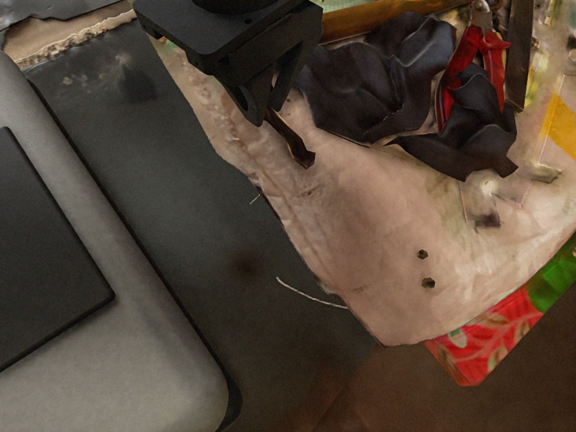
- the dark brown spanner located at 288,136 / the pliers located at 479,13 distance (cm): 21.7
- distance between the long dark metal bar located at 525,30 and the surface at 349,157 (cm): 20.9
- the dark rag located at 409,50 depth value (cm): 37.6
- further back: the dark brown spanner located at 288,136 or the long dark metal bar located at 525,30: long dark metal bar
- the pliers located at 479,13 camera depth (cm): 39.9
